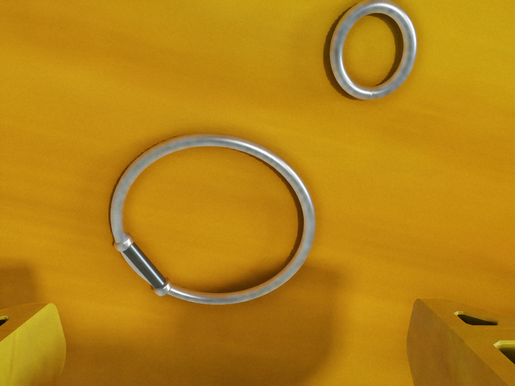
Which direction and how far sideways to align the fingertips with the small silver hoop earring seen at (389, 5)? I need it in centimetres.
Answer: 3.0 centimetres right
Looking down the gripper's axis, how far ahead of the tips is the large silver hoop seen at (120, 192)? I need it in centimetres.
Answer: 3.2 centimetres
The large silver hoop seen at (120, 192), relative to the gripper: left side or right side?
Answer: left
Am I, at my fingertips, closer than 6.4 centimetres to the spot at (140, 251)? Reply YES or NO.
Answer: YES
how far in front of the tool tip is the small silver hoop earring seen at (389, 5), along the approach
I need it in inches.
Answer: 1.2 inches
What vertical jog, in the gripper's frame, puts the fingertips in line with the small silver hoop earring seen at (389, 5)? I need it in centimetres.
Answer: 5.6 centimetres up
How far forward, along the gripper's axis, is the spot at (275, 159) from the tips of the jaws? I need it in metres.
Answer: 0.032 metres
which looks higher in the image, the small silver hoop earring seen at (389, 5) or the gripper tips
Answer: the small silver hoop earring seen at (389, 5)
